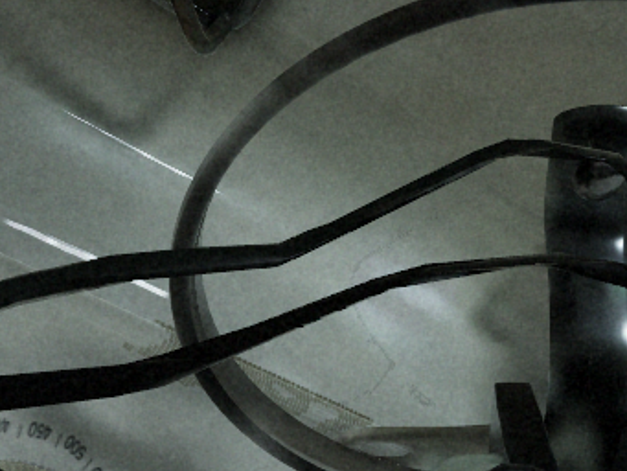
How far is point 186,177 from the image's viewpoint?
0.39 metres

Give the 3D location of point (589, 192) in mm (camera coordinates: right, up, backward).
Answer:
(47, 7, -140)

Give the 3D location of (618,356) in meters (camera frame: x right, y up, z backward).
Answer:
(0.051, -0.020, -0.138)

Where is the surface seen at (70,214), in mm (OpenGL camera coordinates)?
(-95, 8, -349)

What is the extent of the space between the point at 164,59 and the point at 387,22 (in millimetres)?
247

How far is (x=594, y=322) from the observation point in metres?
0.14

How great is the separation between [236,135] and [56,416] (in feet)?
0.47

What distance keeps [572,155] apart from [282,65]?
26.6cm

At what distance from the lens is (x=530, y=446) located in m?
0.13

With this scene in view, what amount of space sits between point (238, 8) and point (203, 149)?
0.07 meters

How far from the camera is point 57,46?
1.202ft

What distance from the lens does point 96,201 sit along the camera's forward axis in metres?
0.36

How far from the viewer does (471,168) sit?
106 millimetres

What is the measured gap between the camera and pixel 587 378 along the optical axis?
13.8 centimetres

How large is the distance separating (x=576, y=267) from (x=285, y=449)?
5.12 inches

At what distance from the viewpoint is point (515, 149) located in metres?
0.11

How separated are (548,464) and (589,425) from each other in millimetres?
17

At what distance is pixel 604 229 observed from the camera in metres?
0.15
